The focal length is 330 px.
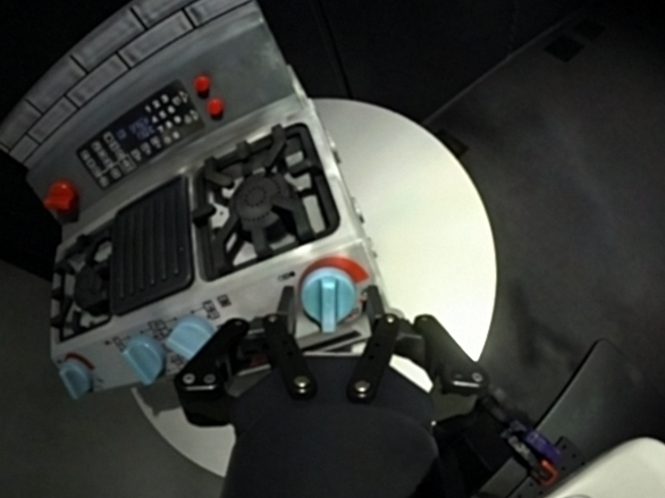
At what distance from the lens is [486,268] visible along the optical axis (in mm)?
553

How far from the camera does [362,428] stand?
0.269 ft

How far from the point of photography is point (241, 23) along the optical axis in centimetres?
25.6

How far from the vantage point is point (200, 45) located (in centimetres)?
26.1

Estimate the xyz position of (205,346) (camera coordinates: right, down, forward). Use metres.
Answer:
(-0.061, 0.047, 0.147)

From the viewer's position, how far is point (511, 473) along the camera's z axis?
0.38 m

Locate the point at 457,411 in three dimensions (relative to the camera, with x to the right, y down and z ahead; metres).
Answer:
(0.055, 0.070, 0.126)

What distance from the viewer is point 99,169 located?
0.31m

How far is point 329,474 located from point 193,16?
0.35 meters

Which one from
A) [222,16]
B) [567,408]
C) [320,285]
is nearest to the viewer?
[320,285]

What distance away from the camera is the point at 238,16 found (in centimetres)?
25.6

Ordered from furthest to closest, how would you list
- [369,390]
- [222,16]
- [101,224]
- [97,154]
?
[101,224] > [97,154] > [222,16] > [369,390]

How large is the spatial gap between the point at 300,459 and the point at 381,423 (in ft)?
0.09

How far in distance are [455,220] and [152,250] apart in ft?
1.70

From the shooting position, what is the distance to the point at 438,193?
631mm

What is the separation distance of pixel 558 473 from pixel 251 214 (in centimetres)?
55.7

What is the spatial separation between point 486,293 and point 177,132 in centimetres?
52.7

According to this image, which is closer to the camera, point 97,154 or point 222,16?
point 222,16

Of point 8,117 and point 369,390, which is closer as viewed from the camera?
point 369,390

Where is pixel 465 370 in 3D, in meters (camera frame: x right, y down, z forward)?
(0.059, 0.054, 0.133)

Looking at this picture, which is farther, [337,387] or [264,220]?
[264,220]

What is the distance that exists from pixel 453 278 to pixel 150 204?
0.49 meters

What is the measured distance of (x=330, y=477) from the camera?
67 millimetres
